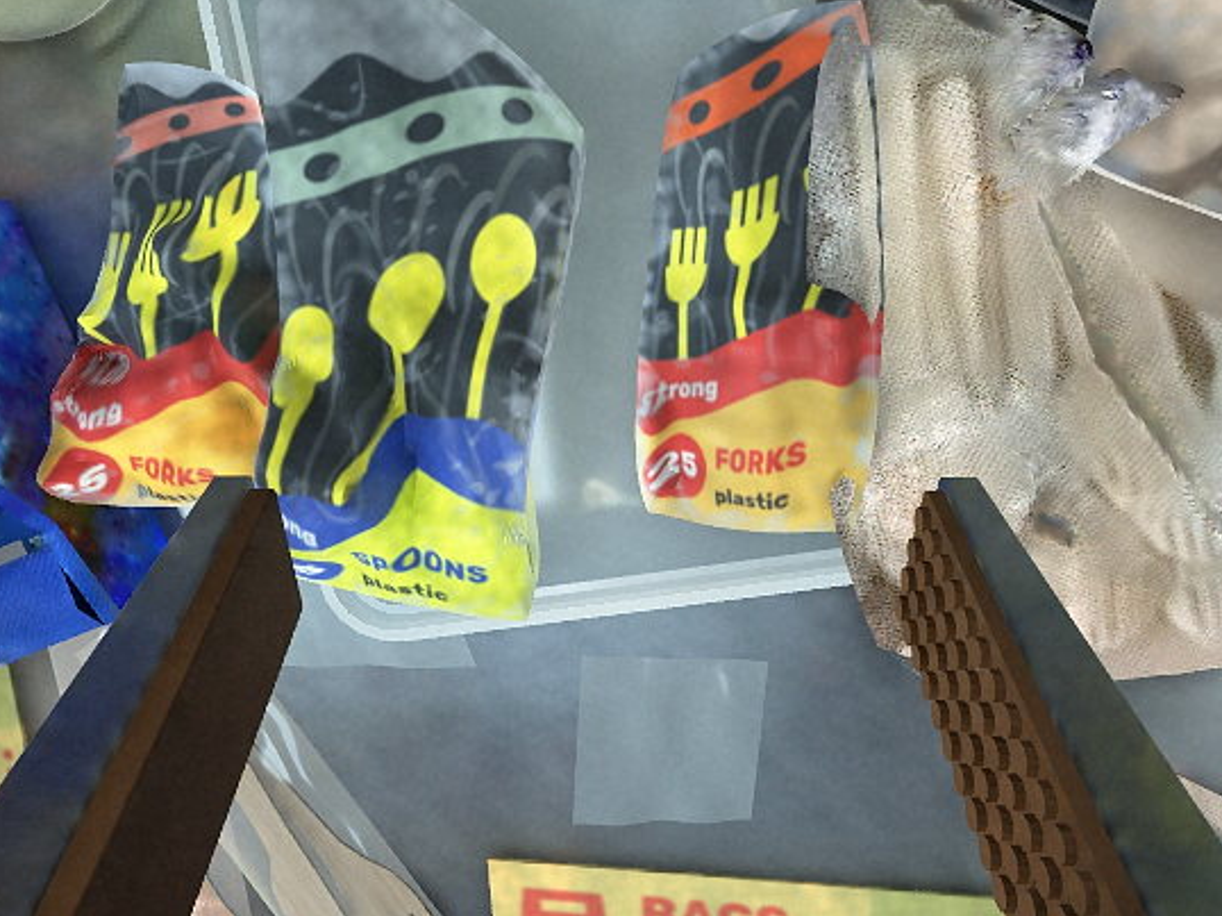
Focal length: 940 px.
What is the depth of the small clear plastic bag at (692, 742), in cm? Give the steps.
Physical size ≈ 6.2 cm
Edge pixels: (577, 739), (758, 744)
Size in pixels = sqrt((758 - 577)^2 + (744 - 739)^2) = 181 px
Depth = focal length * physical size / size in pixels = 940 * 6.2 / 181 = 32.2 cm
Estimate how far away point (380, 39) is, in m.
0.27
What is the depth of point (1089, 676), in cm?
8.7
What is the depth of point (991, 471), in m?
0.29
